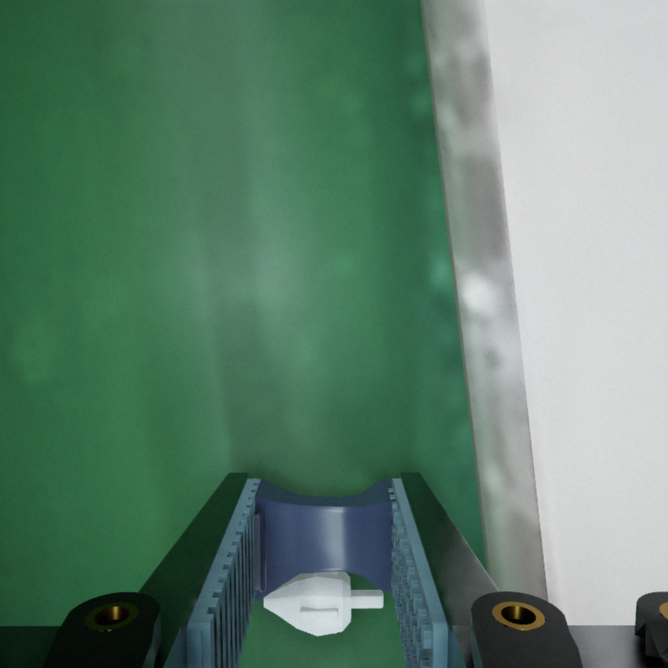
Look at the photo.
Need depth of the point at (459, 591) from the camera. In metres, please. Looks like 0.089 metres.
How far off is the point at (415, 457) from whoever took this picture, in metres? Close to 0.154 metres.
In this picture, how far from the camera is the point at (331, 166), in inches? About 5.8 inches from the camera.
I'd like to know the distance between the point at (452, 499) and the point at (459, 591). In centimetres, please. The distance is about 6.8 centimetres.
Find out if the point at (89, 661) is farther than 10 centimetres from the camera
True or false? false
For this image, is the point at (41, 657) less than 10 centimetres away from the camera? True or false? true
